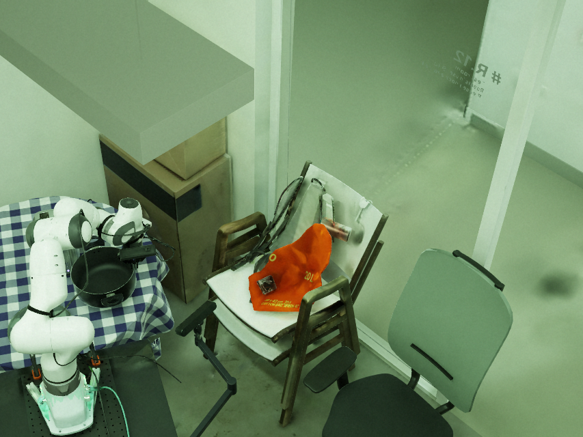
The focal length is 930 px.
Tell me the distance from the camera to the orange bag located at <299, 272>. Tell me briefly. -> It's about 3.90 metres away.
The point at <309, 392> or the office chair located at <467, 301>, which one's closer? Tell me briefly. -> The nearer one is the office chair located at <467, 301>.
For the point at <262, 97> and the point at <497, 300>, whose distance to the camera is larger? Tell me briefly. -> The point at <262, 97> is farther.
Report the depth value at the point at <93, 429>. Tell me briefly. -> Estimated at 3.09 metres.
